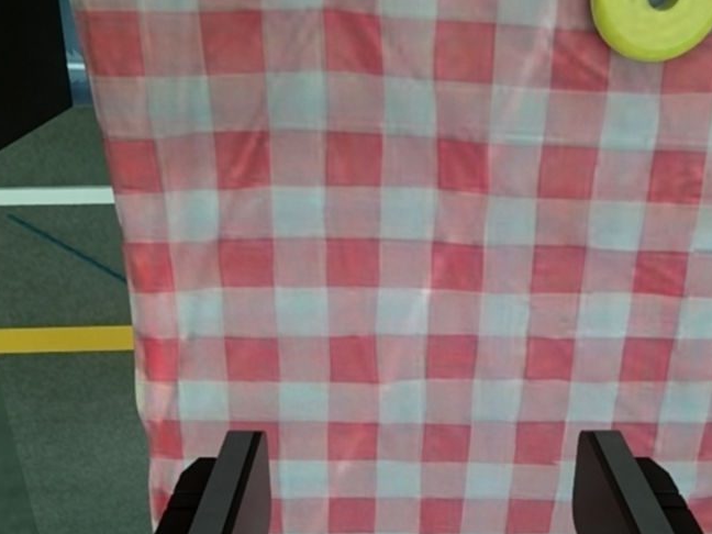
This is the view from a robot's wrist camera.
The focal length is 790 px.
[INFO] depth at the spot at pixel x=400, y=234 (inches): 17.8
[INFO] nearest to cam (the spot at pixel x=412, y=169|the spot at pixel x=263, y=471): spot at pixel x=263, y=471
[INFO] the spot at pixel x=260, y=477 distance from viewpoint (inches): 5.7
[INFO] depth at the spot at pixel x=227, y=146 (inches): 17.0
